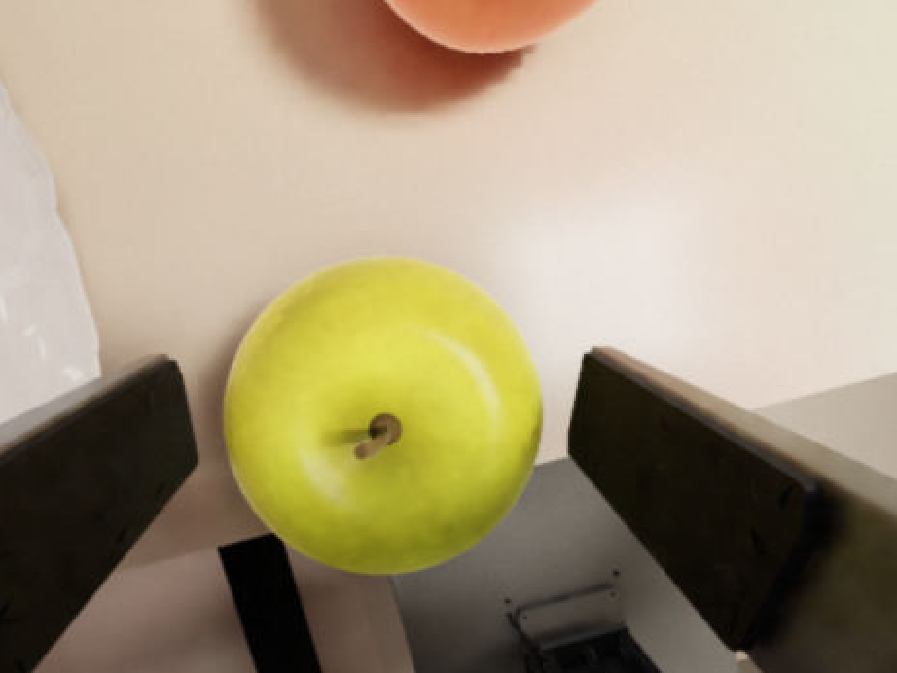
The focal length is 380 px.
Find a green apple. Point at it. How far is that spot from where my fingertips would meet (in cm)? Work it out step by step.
Where the fingertips would meet: pixel (384, 410), depth ~ 7.9 cm
Green apple: pixel (341, 378), depth ~ 6.1 cm
Forward = object depth - fingertip depth = 6.1 - 7.9 = -1.8 cm
Right of the fingertips ~ -0.6 cm
Down from the fingertips ~ -0.7 cm
Distance = sqrt(forward**2 + right**2 + down**2) = sqrt((-1.8)**2 + (-0.6)**2 + (-0.7)**2) = 2.0 cm
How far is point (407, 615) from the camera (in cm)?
61.7
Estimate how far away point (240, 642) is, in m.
0.947
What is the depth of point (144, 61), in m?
0.105
